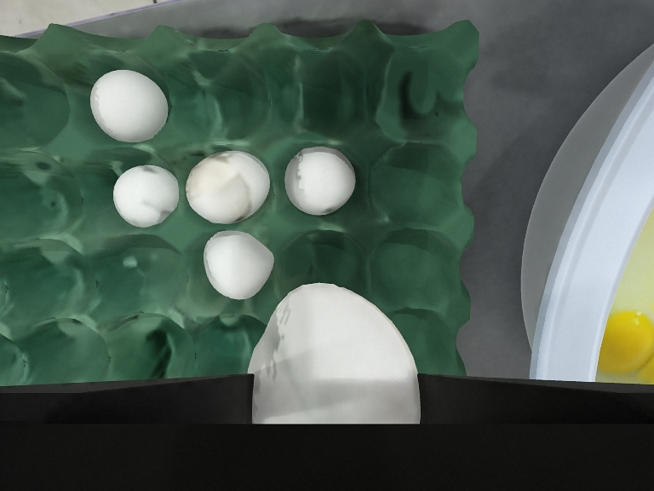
the off-white egg at 209,185 z distance from camera	0.24 meters
the white egg at 320,184–the off-white egg at 209,185 distance	0.06 meters
closest to lens, pixel 606,305 or the white egg at 320,184	Pixel 606,305
pixel 136,239 distance to camera	0.28 meters
pixel 337,164 depth (from camera)	0.25 meters
pixel 606,305 ↔ pixel 221,446 distance	0.16 meters
pixel 625,376 or pixel 209,220 in front	Pixel 209,220
pixel 0,115 vs pixel 221,446 farther	Pixel 0,115
